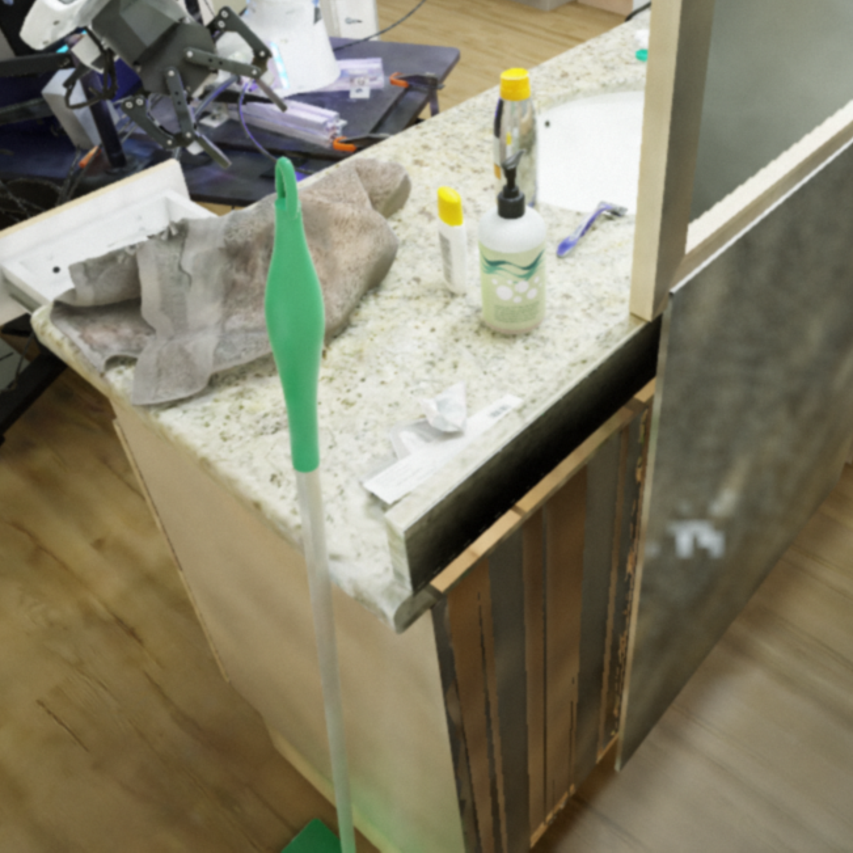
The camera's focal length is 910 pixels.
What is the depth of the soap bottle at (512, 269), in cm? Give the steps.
Physical size: about 6.6 cm
Endpoints: (479, 269), (546, 269)
Apparent size = 546 - 479 = 67 px
Depth = focal length * physical size / apparent size = 910 * 6.6 / 67 = 89.6 cm
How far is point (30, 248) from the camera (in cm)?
117.7
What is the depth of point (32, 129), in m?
1.51
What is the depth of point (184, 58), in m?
0.85
